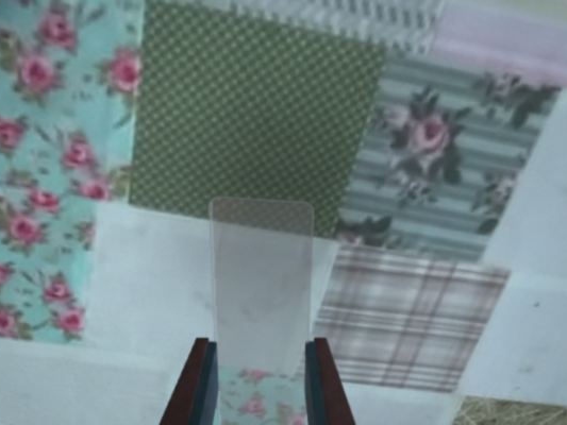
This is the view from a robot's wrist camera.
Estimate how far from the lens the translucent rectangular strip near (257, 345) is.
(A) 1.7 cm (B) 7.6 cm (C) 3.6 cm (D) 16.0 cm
(D) 16.0 cm
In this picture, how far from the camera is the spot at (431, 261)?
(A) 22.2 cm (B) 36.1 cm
(A) 22.2 cm
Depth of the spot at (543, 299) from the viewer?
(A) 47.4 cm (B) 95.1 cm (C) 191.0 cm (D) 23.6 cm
(D) 23.6 cm
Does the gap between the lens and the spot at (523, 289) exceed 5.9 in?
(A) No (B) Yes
(B) Yes
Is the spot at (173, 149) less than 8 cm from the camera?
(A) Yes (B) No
(B) No
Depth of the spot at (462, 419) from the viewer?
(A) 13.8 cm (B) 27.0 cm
(B) 27.0 cm
